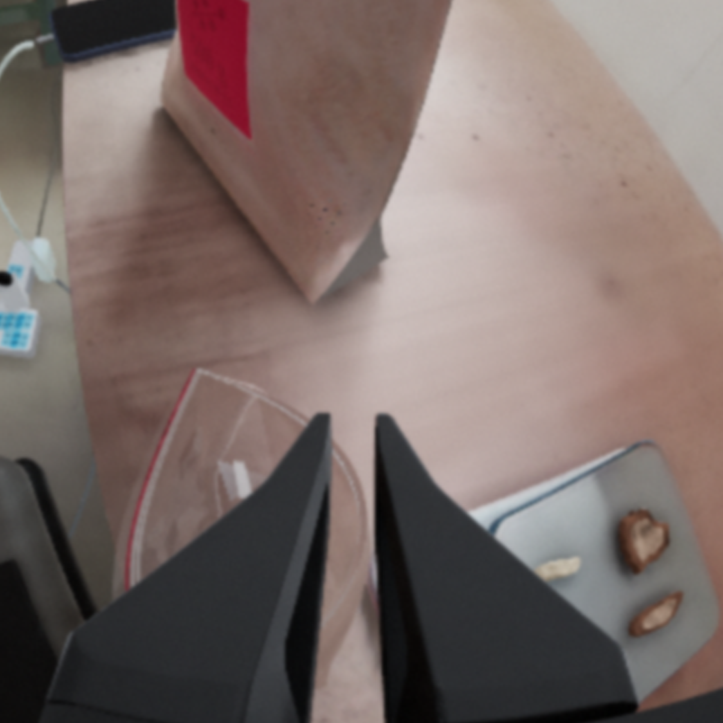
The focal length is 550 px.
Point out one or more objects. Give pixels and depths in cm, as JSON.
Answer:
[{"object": "power strip", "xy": [23, 331], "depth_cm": 77.2}, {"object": "phone", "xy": [70, 32], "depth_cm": 31.3}, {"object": "brown kraft paper bag", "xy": [328, 39], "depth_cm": 16.0}]

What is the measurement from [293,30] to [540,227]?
0.249m

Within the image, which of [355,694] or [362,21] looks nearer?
[362,21]

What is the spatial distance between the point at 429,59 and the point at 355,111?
0.043 m

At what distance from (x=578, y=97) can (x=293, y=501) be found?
1.644 ft

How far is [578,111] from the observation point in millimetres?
436

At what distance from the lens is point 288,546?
0.064 m

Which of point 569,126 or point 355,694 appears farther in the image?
point 569,126

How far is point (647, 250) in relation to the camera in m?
0.385

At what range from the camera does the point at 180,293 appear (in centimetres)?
27.5

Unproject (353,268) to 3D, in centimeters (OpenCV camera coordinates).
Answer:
(-0.4, -4.7, 27.6)

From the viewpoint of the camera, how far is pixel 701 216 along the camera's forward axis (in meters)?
0.428

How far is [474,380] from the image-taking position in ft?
0.987

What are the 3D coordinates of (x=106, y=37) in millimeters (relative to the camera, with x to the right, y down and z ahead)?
(-186, -229, 319)

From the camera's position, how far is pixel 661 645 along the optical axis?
0.770 ft

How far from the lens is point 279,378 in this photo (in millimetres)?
272

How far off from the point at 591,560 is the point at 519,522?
0.150 feet

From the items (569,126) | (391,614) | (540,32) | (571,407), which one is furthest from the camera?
(540,32)
